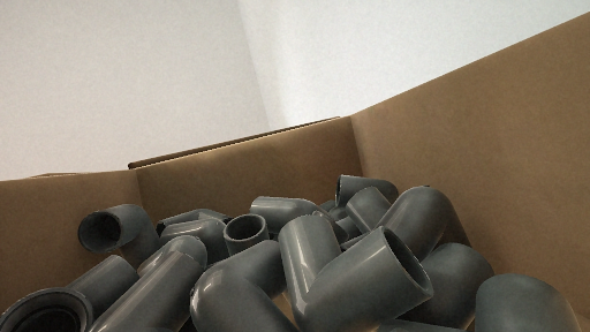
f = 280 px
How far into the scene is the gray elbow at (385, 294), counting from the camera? I'd estimate 8.1 centimeters.
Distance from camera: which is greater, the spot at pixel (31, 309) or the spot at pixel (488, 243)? The more distant is the spot at pixel (488, 243).
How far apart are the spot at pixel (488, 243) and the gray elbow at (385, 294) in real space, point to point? I get 8.6 centimeters.
